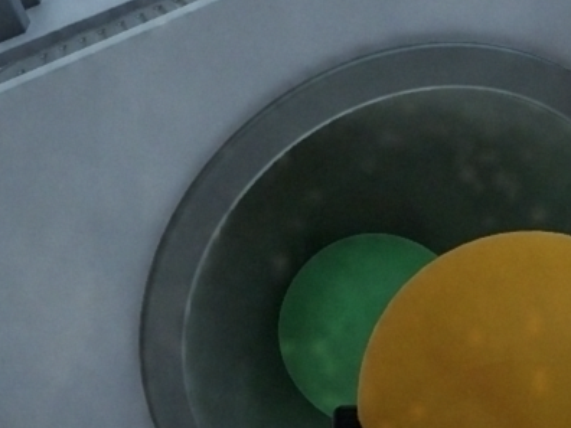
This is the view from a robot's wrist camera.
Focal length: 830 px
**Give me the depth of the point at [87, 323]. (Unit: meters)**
Depth: 0.217 meters.

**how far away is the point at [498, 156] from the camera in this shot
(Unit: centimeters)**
27.4 centimeters, roughly.

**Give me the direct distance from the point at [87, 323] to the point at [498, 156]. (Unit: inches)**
The distance is about 5.6 inches.

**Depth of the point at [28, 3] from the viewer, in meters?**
0.397 meters from the camera.

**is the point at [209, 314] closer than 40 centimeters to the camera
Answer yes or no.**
Yes

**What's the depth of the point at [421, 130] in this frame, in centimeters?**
About 27.1 centimeters.

